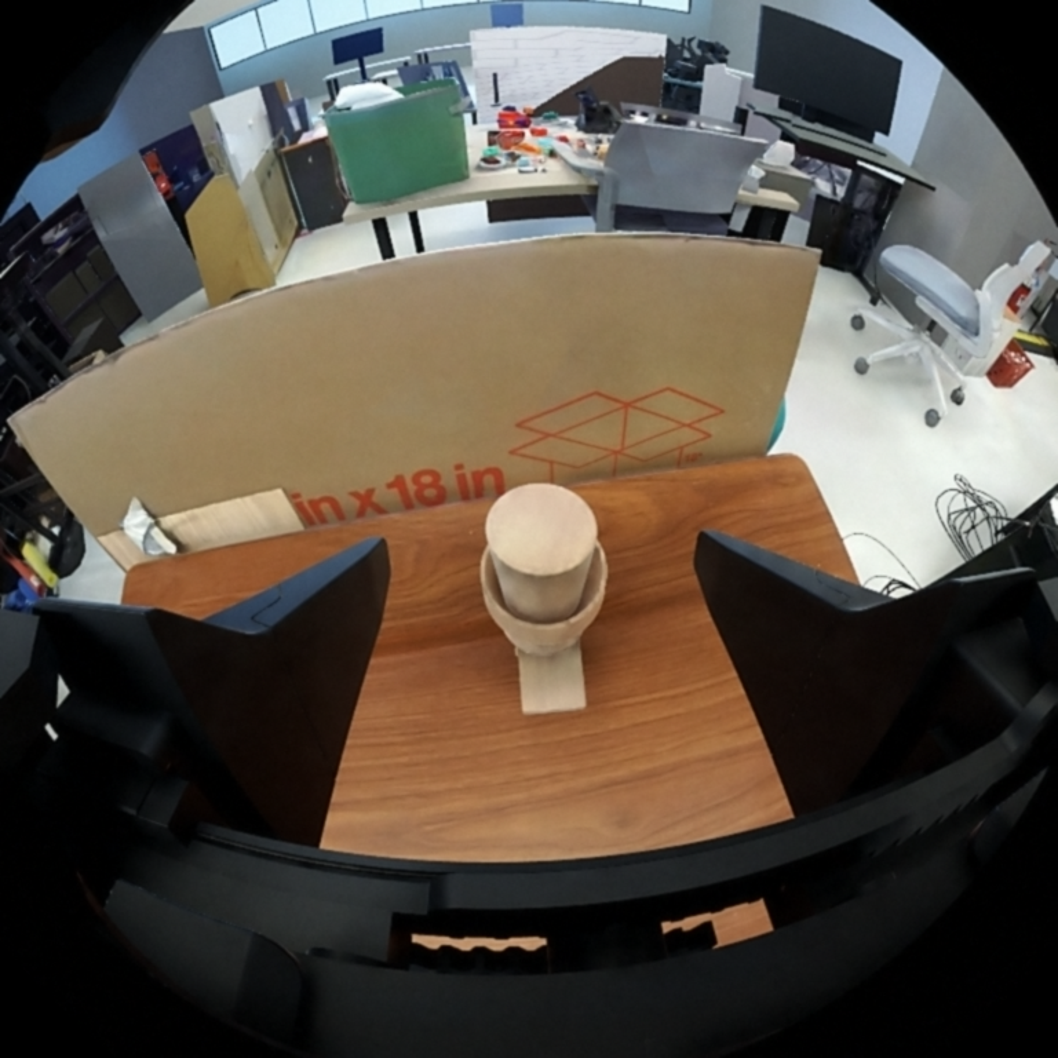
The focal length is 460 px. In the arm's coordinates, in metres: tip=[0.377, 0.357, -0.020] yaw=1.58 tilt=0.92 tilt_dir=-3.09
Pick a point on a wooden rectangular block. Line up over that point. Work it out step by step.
Wooden rectangular block: at (554, 685)
Where the gripper would land: (545, 569)
Offset right in the image ≈ 0.004 m
Offset up in the image ≈ -0.016 m
Image right, in the arm's axes = (cos(yaw), sin(yaw)) = (cos(1.58), sin(1.58)) = (-0.009, 1.000)
Image up, in the arm's axes = (-sin(yaw), cos(yaw)) = (-1.000, -0.009)
Move = offset right × image right + offset up × image up = 0.004 × (-0.009, 1.000) + (-0.016) × (-1.000, -0.009) = (0.016, 0.004) m
New position = tip + move = (0.377, 0.357) + (0.016, 0.004) = (0.393, 0.361) m
Distance to move = √(0.016² + 0.004²) = 0.016 m
Lined up before moving (within 0.02 m)? 0.016 < 0.02, so yes
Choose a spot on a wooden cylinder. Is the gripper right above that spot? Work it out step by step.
Wooden cylinder: at (558, 553)
Where the gripper would land: (545, 569)
Offset right in the image ≈ 0.004 m
Offset up in the image ≈ 0.005 m
Image right, in the arm's axes = (cos(yaw), sin(yaw)) = (cos(1.58), sin(1.58)) = (-0.009, 1.000)
Image up, in the arm's axes = (-sin(yaw), cos(yaw)) = (-1.000, -0.009)
Move = offset right × image right + offset up × image up = 0.004 × (-0.009, 1.000) + 0.005 × (-1.000, -0.009) = (-0.005, 0.004) m
New position = tip + move = (0.377, 0.357) + (-0.005, 0.004) = (0.372, 0.361) m
Distance to move = √((-0.005)² + 0.004²) = 0.006 m
Lined up (within 0.02 m)? 0.006 < 0.02, so yes
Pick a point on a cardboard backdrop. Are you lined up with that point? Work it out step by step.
Cardboard backdrop: at (677, 327)
Where the gripper would land: (545, 569)
Offset right in the image ≈ 0.091 m
Offset up in the image ≈ 0.178 m
Image right, in the arm's axes = (cos(yaw), sin(yaw)) = (cos(1.58), sin(1.58)) = (-0.009, 1.000)
Image up, in the arm's axes = (-sin(yaw), cos(yaw)) = (-1.000, -0.009)
Move = offset right × image right + offset up × image up = 0.091 × (-0.009, 1.000) + 0.178 × (-1.000, -0.009) = (-0.179, 0.089) m
New position = tip + move = (0.377, 0.357) + (-0.179, 0.089) = (0.198, 0.446) m
Distance to move = √((-0.179)² + 0.089²) = 0.200 m
Lined up (within 0.02 m)? 0.200 ≥ 0.02, so no
